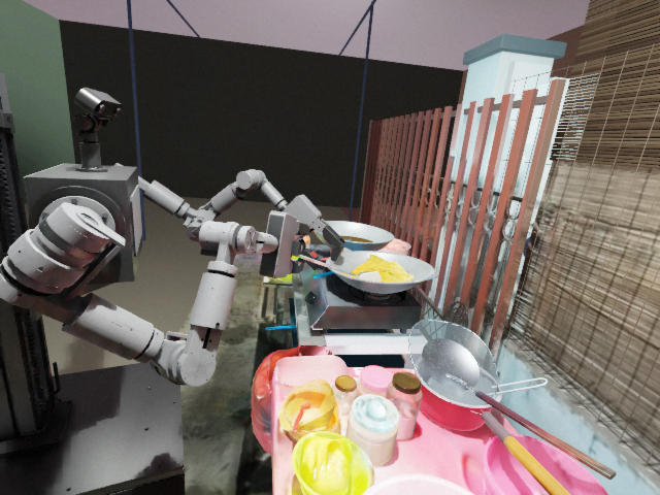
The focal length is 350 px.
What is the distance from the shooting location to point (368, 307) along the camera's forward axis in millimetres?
1175

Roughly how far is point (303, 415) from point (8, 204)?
844 millimetres

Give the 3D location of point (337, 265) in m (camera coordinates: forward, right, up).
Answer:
(1.332, 0.029, -0.068)

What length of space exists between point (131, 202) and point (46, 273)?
34.6cm

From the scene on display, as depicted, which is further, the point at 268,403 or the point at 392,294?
the point at 392,294

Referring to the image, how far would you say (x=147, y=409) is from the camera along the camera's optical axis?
43.75 inches

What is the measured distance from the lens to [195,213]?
134.7 centimetres

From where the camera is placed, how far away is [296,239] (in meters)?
1.34

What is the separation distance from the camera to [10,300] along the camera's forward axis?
0.52 m

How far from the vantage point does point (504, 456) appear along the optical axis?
0.75 metres

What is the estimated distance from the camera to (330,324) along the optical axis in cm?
117.2

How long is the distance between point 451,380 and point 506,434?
0.633ft

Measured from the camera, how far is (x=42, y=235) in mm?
515

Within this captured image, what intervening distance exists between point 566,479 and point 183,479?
36.20 inches

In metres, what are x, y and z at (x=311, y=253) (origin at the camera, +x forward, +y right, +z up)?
(1.342, -0.069, -0.022)

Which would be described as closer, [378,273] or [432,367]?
[432,367]

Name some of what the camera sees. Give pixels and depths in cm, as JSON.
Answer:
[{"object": "red pot", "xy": [452, 417], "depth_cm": 81.5}, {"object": "skimmer", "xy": [464, 370], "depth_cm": 92.2}, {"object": "metal spatula", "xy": [375, 276], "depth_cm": 123.1}, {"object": "dark lidded jar", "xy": [403, 400], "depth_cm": 75.1}]

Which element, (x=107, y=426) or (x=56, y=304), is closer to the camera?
(x=56, y=304)
